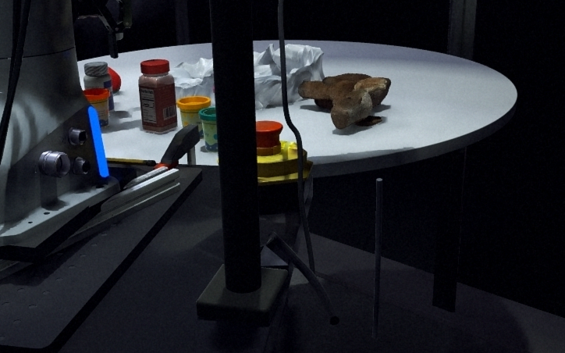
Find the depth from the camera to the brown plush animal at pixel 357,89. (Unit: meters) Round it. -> 1.10 m
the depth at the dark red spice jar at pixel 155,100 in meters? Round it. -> 1.09 m
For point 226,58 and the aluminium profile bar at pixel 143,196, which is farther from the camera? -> the aluminium profile bar at pixel 143,196
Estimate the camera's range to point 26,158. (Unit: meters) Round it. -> 0.63 m
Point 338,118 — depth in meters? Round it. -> 1.07 m
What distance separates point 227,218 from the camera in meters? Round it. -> 0.56 m
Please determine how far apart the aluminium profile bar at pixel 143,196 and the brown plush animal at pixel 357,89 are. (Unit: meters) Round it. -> 0.45 m
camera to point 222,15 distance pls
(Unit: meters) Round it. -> 0.51 m
